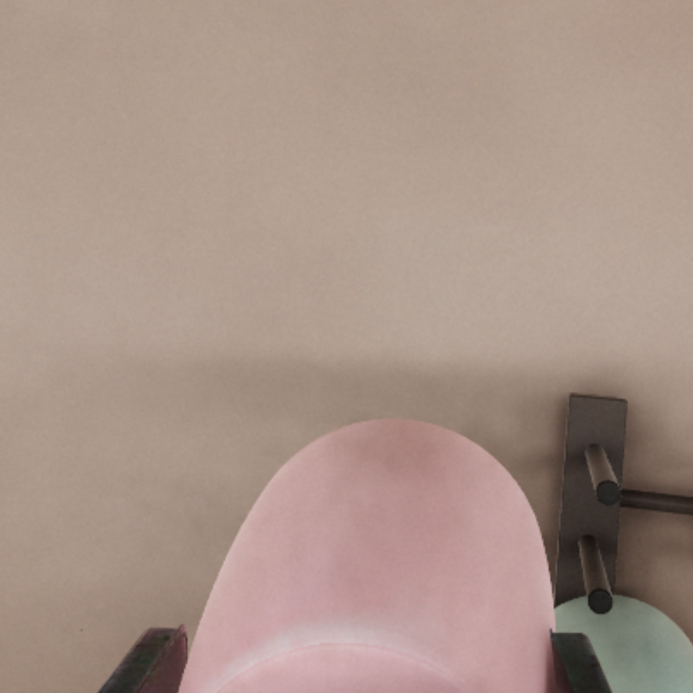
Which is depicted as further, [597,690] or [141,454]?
[141,454]

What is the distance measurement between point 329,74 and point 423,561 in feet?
0.997

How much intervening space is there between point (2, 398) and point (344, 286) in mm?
193

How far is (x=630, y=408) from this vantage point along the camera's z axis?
34.1 cm

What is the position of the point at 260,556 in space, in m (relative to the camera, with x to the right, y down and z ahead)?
(-0.015, 0.037, 0.140)

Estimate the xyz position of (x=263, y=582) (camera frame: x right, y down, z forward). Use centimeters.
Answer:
(-1.3, 3.8, 12.9)

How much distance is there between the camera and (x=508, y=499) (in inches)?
6.96

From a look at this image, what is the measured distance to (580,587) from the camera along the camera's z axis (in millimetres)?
331

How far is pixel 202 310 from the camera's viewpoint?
39.6 centimetres

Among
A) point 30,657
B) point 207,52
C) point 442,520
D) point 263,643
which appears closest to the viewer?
point 263,643

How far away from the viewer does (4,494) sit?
0.426m

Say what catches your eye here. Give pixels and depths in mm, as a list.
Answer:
- black cup rack (588, 418): 329 mm

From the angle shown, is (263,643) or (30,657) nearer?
(263,643)

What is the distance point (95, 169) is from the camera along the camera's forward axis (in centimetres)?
41.2

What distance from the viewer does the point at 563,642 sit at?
140 millimetres

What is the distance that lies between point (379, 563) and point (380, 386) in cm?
24.8

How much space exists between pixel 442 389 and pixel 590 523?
0.089 metres

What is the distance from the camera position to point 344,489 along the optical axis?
0.506ft
